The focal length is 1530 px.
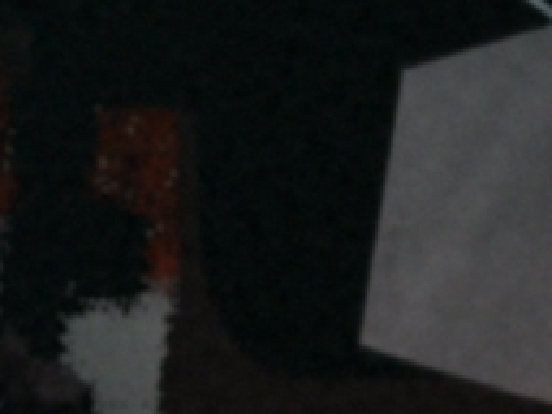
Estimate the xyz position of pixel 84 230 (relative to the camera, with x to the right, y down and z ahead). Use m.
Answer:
(-0.004, 0.000, 0.028)

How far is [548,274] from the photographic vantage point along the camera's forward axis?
0.028 metres

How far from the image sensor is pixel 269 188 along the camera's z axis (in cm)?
2.8

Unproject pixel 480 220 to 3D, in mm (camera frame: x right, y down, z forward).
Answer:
(4, 0, 28)

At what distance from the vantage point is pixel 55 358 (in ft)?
0.095

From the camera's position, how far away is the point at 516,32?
27 millimetres

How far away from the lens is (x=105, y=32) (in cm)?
2.7

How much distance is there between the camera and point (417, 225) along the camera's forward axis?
2.8cm

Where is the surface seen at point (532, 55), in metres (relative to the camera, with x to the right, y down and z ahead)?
(0.005, -0.003, 0.027)

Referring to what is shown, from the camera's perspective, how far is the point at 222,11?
2.7cm

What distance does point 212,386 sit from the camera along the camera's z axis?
29mm

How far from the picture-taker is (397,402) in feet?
0.093
